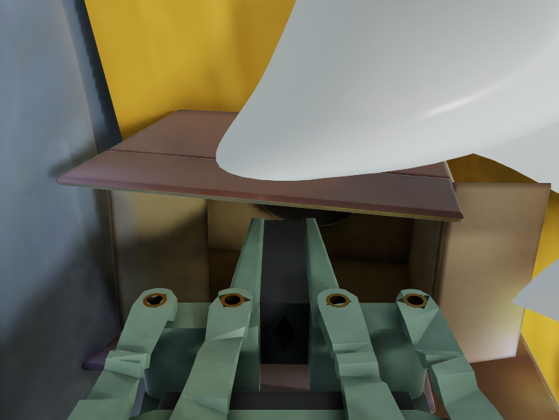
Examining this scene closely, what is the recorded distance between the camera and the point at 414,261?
0.27m

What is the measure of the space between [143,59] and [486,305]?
0.692 ft

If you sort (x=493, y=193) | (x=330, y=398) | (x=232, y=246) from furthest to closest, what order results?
(x=232, y=246) → (x=493, y=193) → (x=330, y=398)

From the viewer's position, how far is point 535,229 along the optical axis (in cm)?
20.0

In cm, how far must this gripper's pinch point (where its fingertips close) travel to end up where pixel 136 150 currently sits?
7.2

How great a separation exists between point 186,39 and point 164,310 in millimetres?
188

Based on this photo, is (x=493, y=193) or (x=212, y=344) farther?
(x=493, y=193)

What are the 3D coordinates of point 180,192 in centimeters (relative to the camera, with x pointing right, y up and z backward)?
(-3.1, 0.5, -16.4)

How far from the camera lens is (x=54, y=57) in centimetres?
21.4

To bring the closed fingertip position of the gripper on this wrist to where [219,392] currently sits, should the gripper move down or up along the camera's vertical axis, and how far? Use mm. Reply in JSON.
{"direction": "down", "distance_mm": 22}

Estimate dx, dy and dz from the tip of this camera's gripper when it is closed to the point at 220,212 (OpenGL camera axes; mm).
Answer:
(-36, 12, -118)

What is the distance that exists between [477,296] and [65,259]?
0.530 feet

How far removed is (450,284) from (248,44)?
6.20 inches

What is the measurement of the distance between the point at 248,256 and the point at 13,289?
0.08 m

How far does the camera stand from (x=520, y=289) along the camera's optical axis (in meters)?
0.21

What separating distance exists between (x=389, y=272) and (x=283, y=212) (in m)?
0.07

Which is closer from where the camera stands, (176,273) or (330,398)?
(330,398)

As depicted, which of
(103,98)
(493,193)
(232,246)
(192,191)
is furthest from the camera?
(103,98)

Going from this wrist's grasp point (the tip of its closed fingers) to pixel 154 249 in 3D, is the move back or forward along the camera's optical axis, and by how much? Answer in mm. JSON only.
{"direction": "forward", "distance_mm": 37}

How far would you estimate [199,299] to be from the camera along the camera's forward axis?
0.780 ft

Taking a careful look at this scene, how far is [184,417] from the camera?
98 mm

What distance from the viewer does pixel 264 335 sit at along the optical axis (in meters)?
0.14

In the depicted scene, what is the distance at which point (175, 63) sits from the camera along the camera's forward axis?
0.921ft

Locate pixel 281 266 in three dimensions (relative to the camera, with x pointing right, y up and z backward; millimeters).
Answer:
(1, -17, -156)

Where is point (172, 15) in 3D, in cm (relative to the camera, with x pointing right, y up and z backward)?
(-5.6, 10.1, -27.2)

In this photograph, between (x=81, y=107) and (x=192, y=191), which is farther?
(x=81, y=107)

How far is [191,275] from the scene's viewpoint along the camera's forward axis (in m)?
0.23
